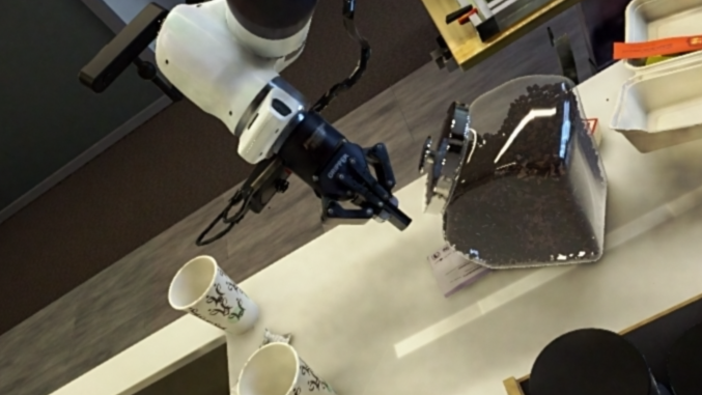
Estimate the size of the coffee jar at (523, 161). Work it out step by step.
Physical size ≈ 21.8 cm
Endpoints: (523, 76), (523, 267)
Apparent size = 267 - 76 = 191 px
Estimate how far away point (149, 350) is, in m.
1.020
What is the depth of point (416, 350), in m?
0.755
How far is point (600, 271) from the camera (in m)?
0.687
